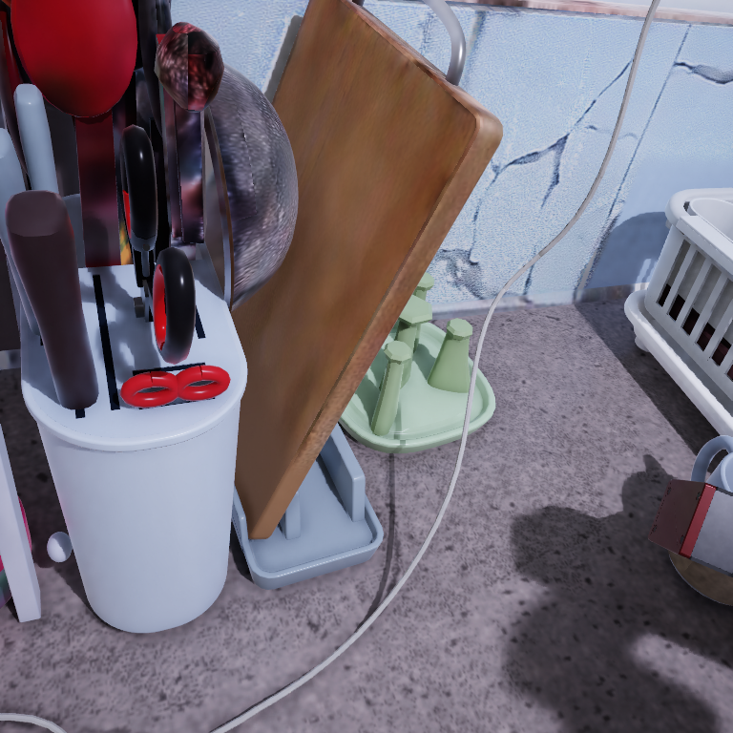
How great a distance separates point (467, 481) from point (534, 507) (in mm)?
57

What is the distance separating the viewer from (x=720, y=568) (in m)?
0.371

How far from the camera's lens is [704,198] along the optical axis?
657 millimetres

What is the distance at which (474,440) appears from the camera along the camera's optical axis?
602 mm

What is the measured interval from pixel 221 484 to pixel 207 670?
0.450 feet

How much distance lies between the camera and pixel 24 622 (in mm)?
425

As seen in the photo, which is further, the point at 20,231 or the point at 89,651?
the point at 89,651

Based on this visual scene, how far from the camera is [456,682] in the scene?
43.9 centimetres

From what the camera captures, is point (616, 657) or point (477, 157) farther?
point (616, 657)

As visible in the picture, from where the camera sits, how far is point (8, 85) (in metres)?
0.310

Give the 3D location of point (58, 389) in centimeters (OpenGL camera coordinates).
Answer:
(-13.4, -1.0, -29.7)

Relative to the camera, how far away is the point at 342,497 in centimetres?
51.2

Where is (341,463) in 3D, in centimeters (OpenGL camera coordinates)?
(-1.9, -7.1, -50.1)

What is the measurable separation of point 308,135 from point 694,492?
318 mm

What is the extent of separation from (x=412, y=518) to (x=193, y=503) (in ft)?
0.728

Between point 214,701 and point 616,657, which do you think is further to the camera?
point 616,657

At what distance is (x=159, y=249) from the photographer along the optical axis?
437mm
